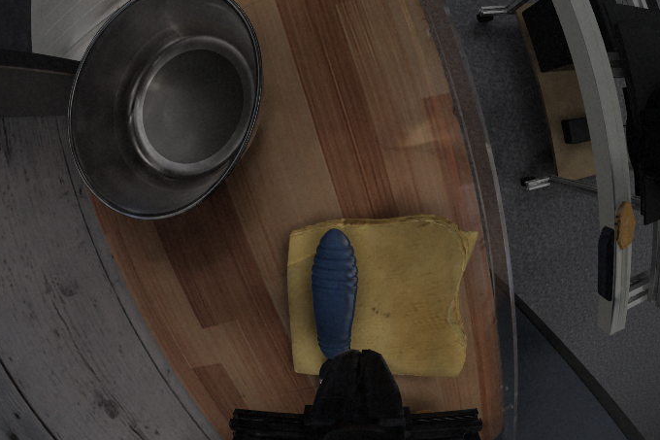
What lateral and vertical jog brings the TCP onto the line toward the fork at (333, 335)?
left: 16 mm and up: 1 mm
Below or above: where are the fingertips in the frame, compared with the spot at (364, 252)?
below
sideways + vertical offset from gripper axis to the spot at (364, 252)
right: 2 mm and up: 46 mm
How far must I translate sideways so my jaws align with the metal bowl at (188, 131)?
left: 102 mm
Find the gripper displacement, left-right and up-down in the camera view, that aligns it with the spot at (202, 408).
left: 136 mm and down: 97 mm
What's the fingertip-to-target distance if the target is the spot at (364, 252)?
63 mm
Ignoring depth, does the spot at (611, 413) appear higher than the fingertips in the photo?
no
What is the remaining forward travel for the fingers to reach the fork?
27 mm
